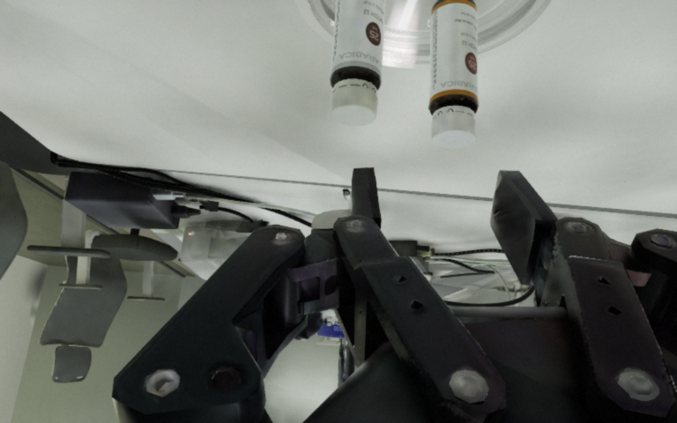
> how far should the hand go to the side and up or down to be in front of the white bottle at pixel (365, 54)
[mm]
Move the gripper 20 mm left and 33 mm up.
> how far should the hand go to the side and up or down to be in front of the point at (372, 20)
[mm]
Move the gripper 16 mm left and 45 mm up.
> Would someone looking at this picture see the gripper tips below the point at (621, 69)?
Yes.
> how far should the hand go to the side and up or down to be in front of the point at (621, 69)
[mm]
Move the gripper 147 mm right and 7 mm up.
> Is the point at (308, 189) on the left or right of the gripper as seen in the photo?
Left!
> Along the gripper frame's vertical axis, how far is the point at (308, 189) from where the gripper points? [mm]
For the arm to point straight at the point at (308, 189), its up/down shift in gripper coordinates is 178 mm down.
